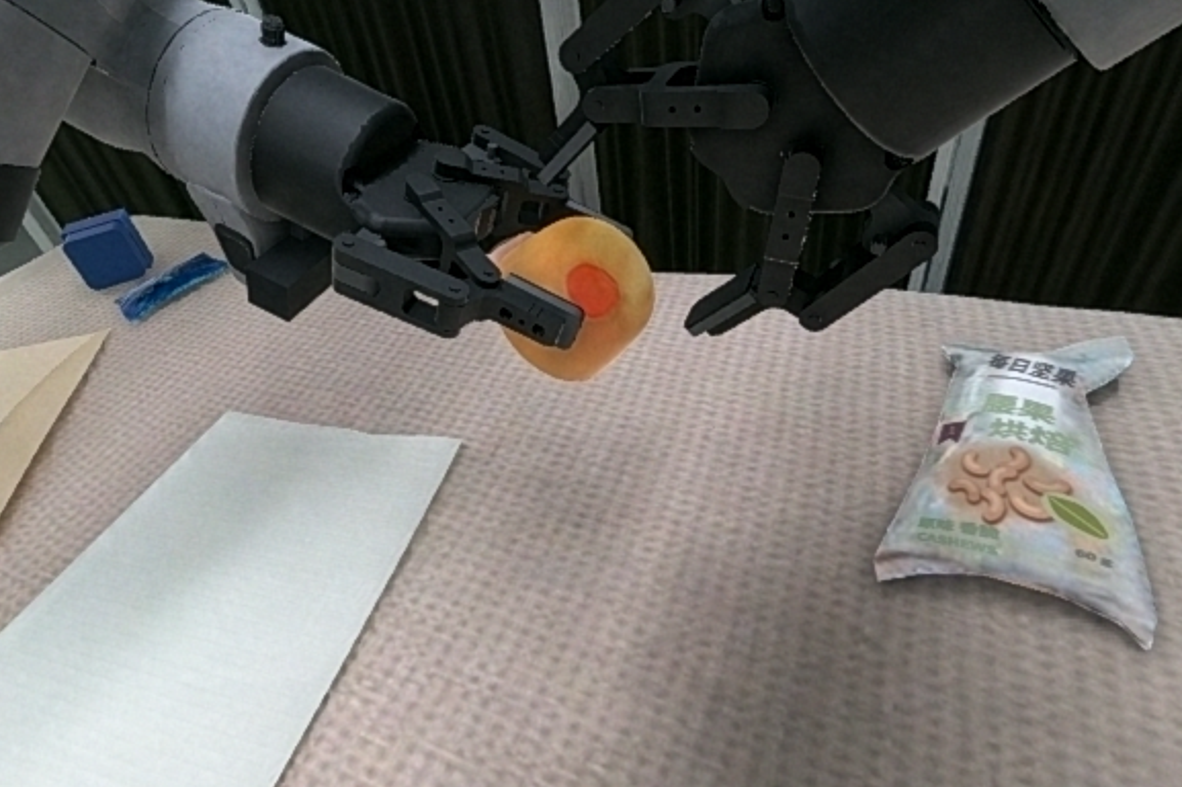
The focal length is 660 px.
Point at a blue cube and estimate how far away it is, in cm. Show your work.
Location: (119, 249)
Edge pixels: (96, 215), (117, 284)
Size in the image = √((117 - 96)² + (284 - 215)²) = 72 px
True size ≈ 8.0 cm
Distance from the camera = focal length · true size / size in the image = 660 · 8.0 / 72 = 73.3 cm
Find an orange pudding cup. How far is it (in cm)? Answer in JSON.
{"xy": [580, 271], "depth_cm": 28.6}
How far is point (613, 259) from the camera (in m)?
0.298
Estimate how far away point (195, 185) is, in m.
0.317
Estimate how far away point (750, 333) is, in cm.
52.0
